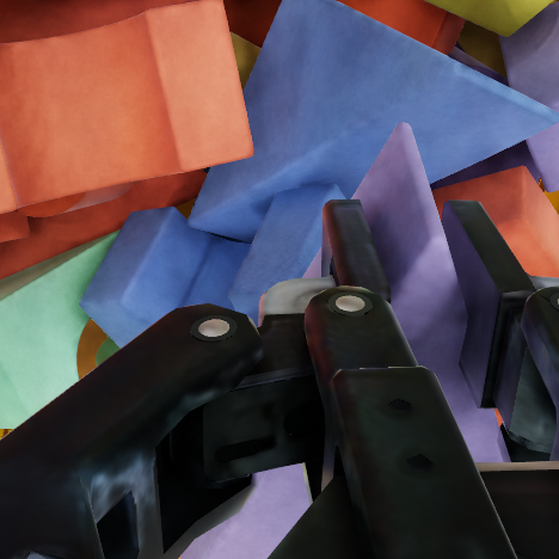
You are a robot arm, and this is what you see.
**Relative to the camera, is the surface at (410, 452) nearer than the red arch near (129, 109)?**
Yes.

**What is the distance between the camera and the surface at (354, 491)?**
8.6 centimeters.

**Determine the distance from the red arch near (129, 109) to the surface at (354, 491).**
15.2 centimeters.

**How far into the scene is the surface at (110, 381), counting from the camera?**
10.3 centimeters.

**distance camera the surface at (220, 321)**
11.5 centimeters.

